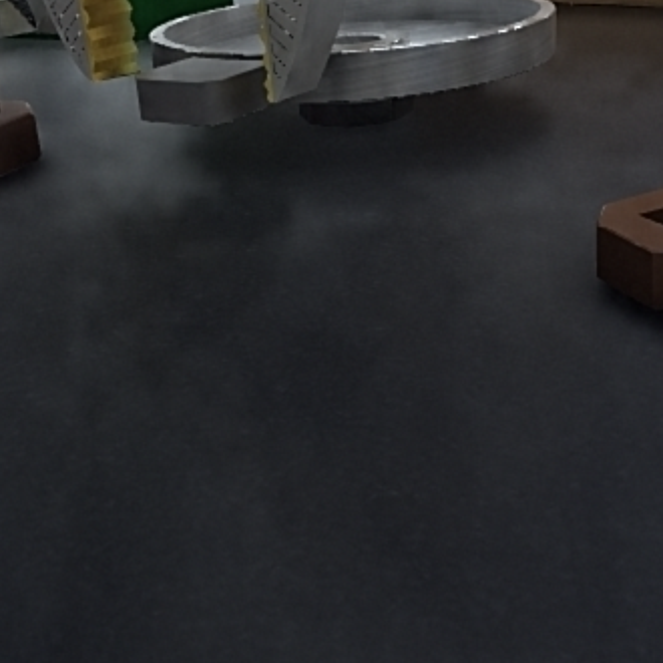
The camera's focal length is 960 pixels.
Could you estimate how far the lid at (451, 27) is from the camera? -> 30.4 cm.
Does the surface at (406, 276) sit beyond the 29 cm mark from the camera? (yes/no) -> No.
How much farther off is the surface at (125, 203) than the surface at (545, 593)? -> 12.1 cm.
From this vantage point, how far off is the surface at (330, 352)? -> 14.8 cm.
From the camera, how far is the surface at (445, 647)? -> 9.4 cm.
what depth is the surface at (455, 85) at -> 22.6 cm.
